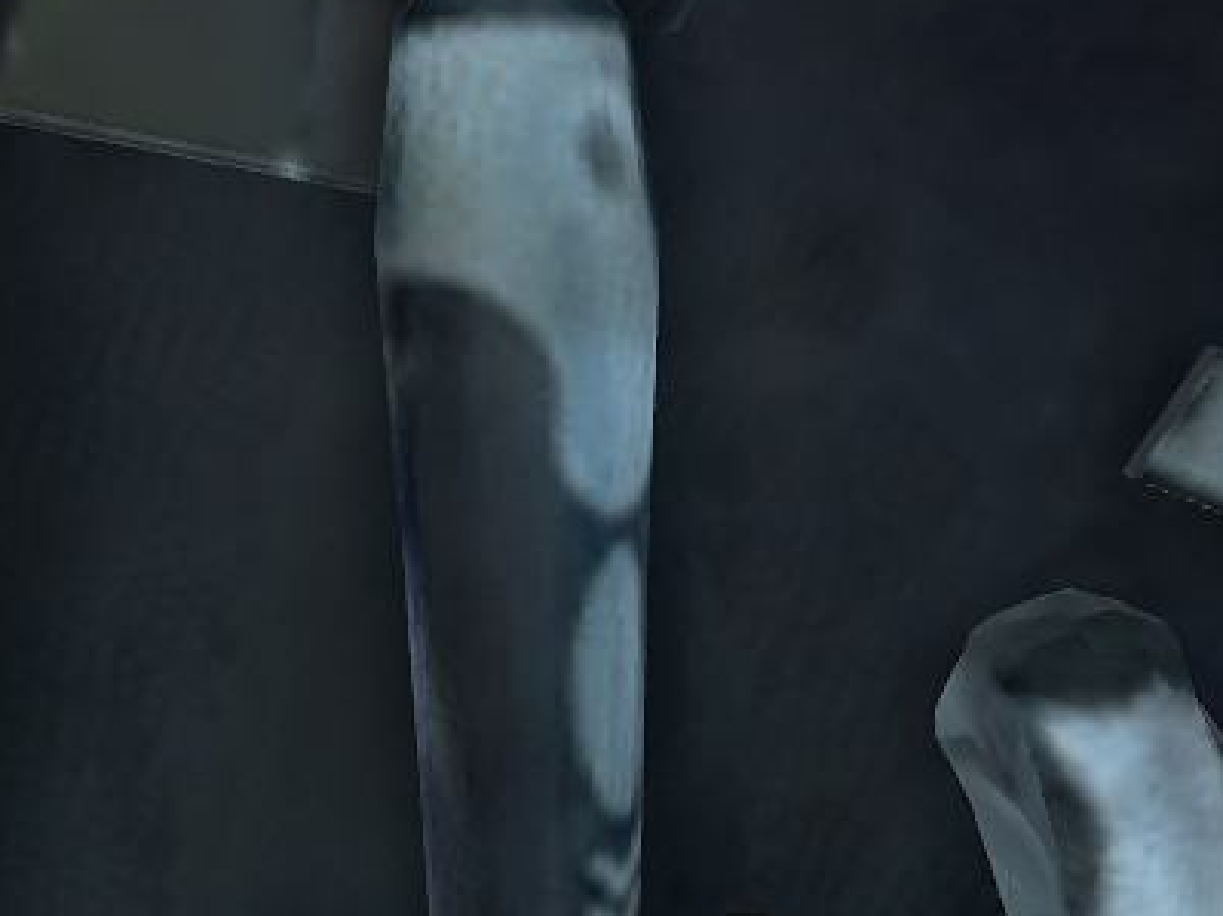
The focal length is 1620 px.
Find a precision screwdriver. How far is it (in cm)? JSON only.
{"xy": [482, 170], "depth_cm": 9.3}
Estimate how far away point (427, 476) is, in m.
0.099
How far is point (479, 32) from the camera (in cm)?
9.2
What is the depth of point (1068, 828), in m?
0.092
